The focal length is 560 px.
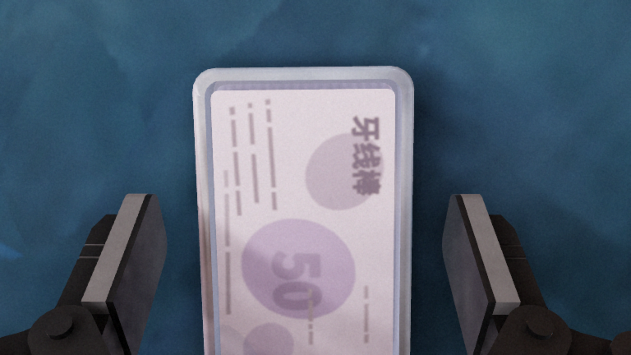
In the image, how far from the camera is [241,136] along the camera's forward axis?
0.477ft

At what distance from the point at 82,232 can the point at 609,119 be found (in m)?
0.165

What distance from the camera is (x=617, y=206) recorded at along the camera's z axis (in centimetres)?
17.2

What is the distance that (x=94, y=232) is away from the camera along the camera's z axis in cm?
13.6

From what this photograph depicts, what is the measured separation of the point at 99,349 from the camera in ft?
0.341

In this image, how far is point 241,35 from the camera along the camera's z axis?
6.49 inches

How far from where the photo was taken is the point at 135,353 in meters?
0.128

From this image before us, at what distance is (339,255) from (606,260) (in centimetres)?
8.9

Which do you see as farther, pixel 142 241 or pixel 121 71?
pixel 121 71

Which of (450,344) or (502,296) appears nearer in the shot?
(502,296)

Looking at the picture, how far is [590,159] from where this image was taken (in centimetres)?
17.0

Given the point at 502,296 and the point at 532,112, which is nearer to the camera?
the point at 502,296

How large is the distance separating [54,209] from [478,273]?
0.128 m

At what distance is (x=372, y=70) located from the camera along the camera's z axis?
5.62 inches

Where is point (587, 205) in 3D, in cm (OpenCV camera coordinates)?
(8.4, 0.9, 17.2)

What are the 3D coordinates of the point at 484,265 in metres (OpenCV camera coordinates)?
(0.037, 0.019, 0.122)

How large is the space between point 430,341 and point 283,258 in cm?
6.3

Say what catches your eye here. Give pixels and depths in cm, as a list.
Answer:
- small plastic case (304, 213): 14.8 cm
